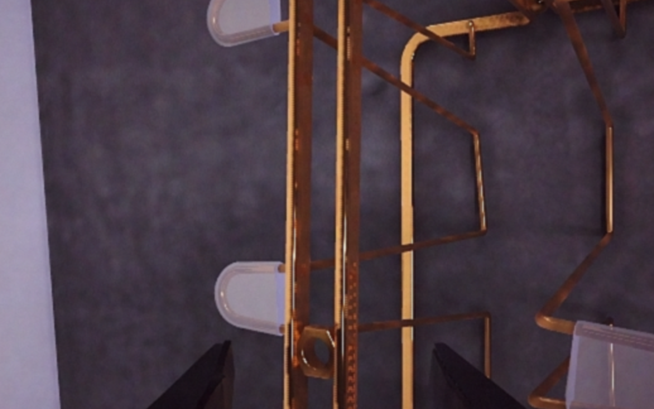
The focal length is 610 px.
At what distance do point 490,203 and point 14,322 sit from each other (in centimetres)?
33.9

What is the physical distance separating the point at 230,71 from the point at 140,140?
85mm

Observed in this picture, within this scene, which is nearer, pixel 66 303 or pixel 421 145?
pixel 421 145

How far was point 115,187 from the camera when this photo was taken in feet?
1.351

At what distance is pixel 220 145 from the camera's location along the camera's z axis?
1.188ft

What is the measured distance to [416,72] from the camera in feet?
0.971

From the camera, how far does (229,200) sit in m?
0.358

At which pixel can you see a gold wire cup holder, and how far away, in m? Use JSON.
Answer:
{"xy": [250, 293], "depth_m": 0.167}

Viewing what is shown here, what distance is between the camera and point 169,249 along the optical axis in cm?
38.4

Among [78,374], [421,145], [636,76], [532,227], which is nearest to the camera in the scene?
[636,76]

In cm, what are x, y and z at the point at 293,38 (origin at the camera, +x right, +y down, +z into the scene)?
(-0.7, -3.3, 12.2)

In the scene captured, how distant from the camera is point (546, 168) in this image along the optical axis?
0.264 meters

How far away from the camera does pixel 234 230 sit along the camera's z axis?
35.6cm

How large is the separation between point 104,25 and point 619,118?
1.087 feet

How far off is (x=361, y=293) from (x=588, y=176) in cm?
12.1

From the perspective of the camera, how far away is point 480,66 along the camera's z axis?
0.917 ft

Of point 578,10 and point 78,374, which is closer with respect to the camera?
point 578,10

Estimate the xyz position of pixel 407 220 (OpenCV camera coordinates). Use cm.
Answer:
(3.9, 0.8, 29.4)
